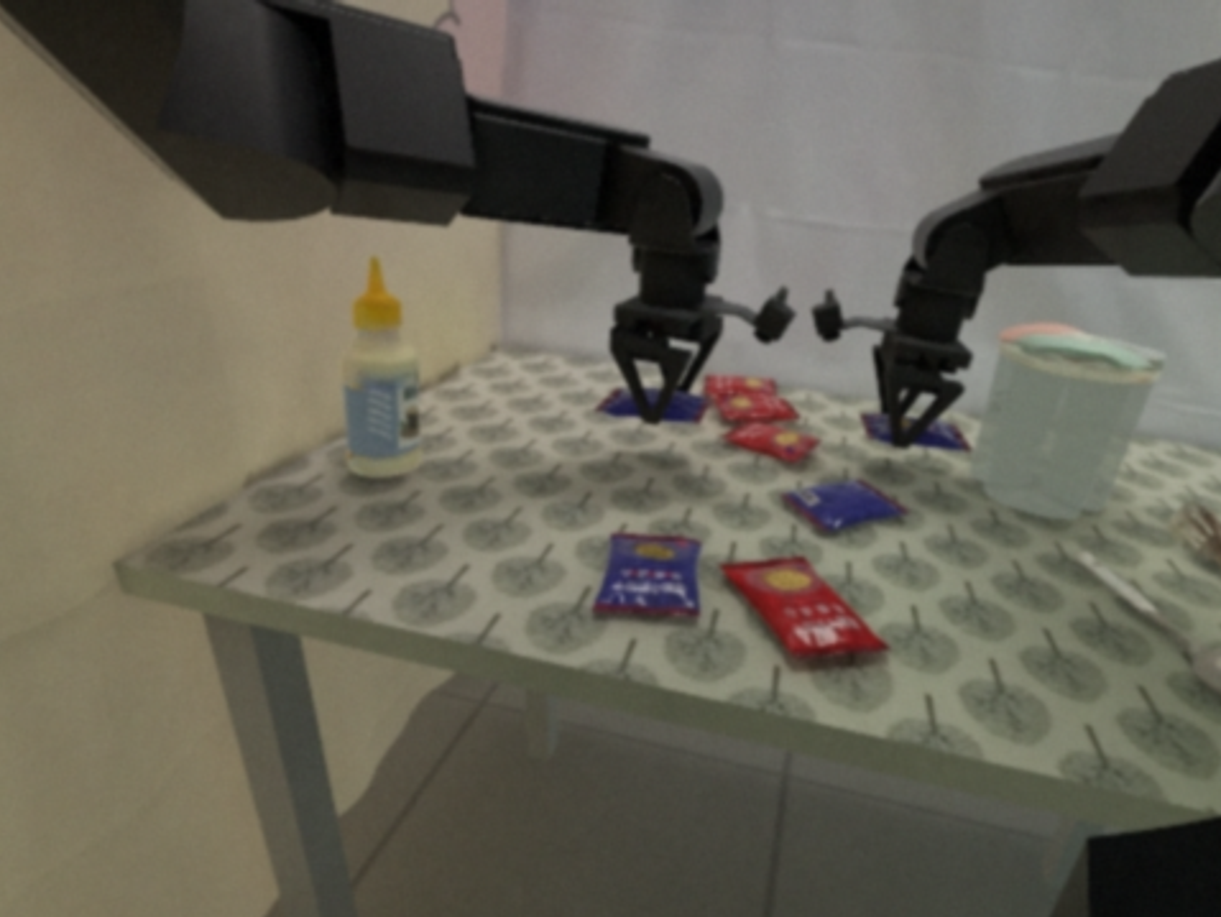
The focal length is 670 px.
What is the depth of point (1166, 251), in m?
0.404
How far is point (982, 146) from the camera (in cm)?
79.1
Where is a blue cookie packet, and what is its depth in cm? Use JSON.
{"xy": [846, 504], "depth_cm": 58.0}
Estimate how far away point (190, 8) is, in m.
0.345
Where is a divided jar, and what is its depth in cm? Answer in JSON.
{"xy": [1079, 415], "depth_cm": 57.4}
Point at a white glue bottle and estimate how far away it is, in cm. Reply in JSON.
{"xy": [381, 420], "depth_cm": 56.2}
